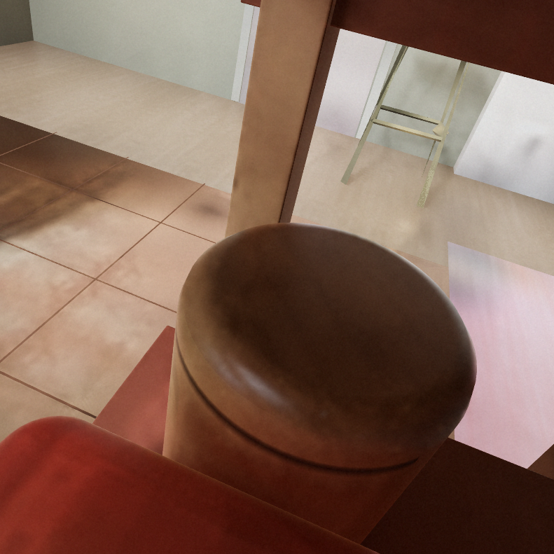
The camera is separated from point <234, 446> by 0.208 m.
The camera is separated from point <269, 477> by 0.209 m.
The camera is separated from point <125, 216> by 1.476 m.
The camera is separated from point <191, 242> by 1.439 m.
The camera is separated from point <257, 482> by 0.215 m.
The camera is separated from point <104, 412> by 0.374 m.
